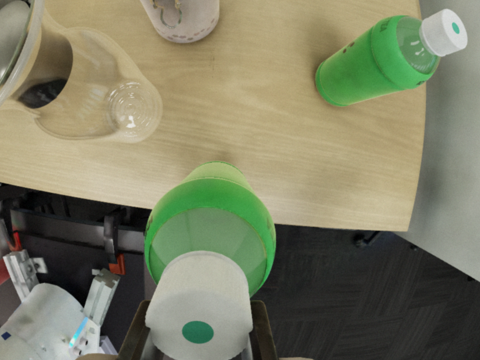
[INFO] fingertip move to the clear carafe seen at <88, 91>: Left by 7 centimetres, up by 9 centimetres, forward by 7 centimetres.
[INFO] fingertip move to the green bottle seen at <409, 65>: Right by 15 centimetres, up by 12 centimetres, forward by 8 centimetres.
